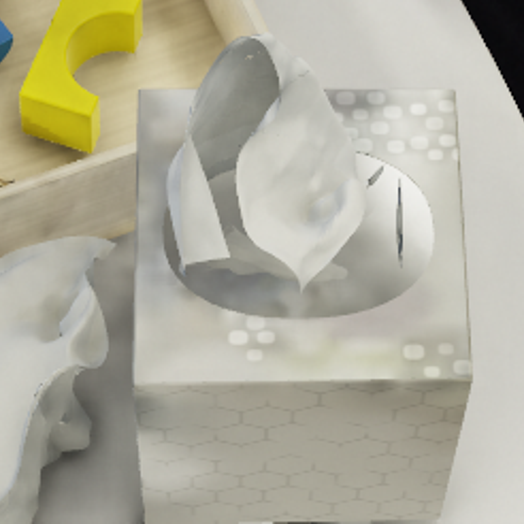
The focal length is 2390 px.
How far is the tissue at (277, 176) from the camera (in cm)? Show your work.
True span ≈ 6.5 cm
Opposite edges: (185, 136), (364, 214)
Span in the image = √((364 - 185)² + (214 - 136)²) = 195 px
Depth = focal length · true span / span in the image = 2390 · 6.5 / 195 = 79.7 cm
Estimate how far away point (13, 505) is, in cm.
87.3
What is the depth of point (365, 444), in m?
0.83
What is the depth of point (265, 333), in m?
0.79
